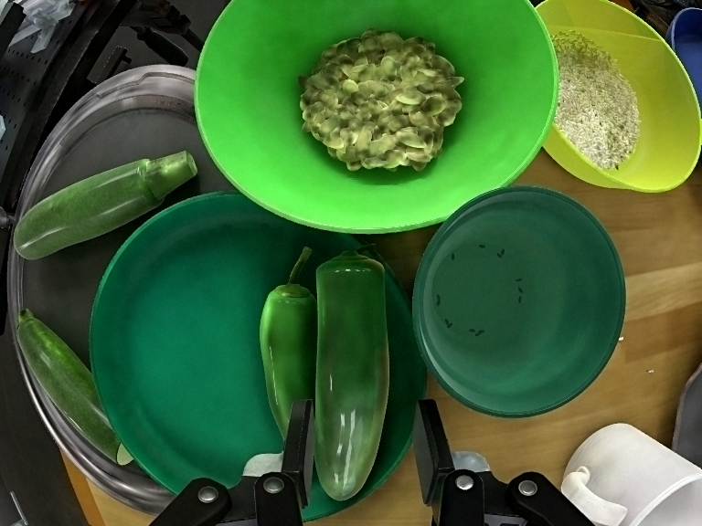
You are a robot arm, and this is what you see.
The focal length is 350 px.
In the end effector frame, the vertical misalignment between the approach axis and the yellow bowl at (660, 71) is 17 cm up.
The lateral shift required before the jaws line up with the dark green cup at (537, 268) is 8 cm to the right.
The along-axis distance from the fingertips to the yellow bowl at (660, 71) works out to 6 cm.
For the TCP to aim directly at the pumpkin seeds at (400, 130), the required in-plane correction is 2 cm to the right and 11 cm up.
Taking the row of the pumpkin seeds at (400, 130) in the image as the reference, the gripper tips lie below it.
